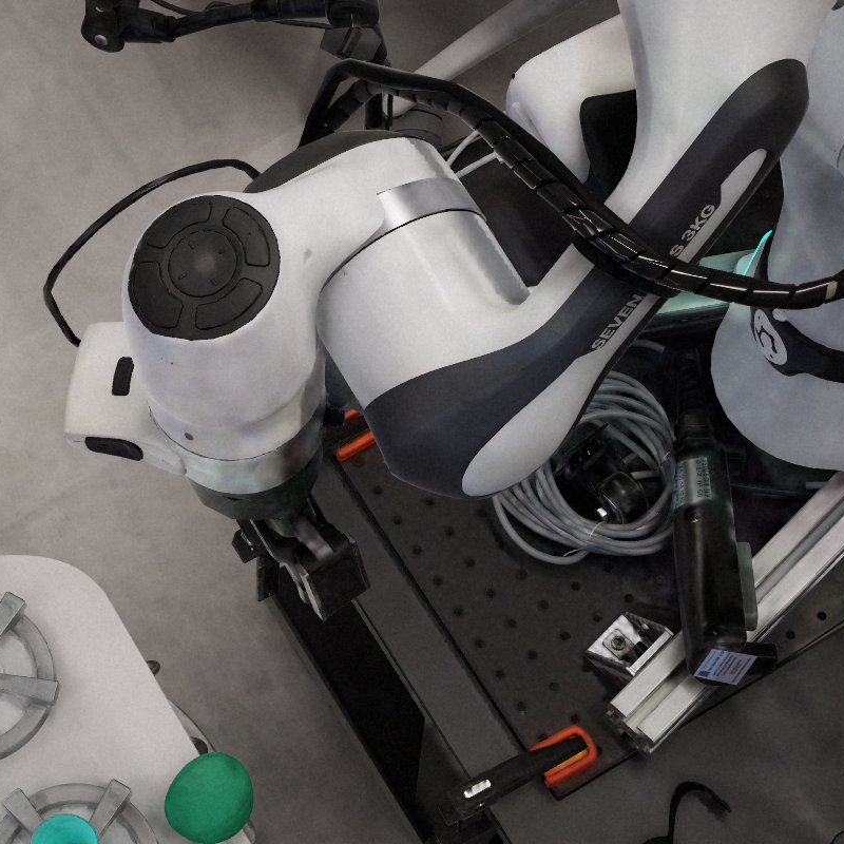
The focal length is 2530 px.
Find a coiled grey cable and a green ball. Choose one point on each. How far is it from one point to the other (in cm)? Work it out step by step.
Coiled grey cable: at (653, 426), depth ≈ 170.1 cm
Green ball: at (223, 797), depth ≈ 183.4 cm
Difference across the image ≈ 39.8 cm
Depth difference = 183.4 - 170.1 = 13.3 cm
Total distance = √(difference across the image² + depth difference²) = √(39.8² + 13.3²) = 42.0 cm
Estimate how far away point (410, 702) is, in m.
2.353
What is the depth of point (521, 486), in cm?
169.3
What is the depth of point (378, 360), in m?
1.150
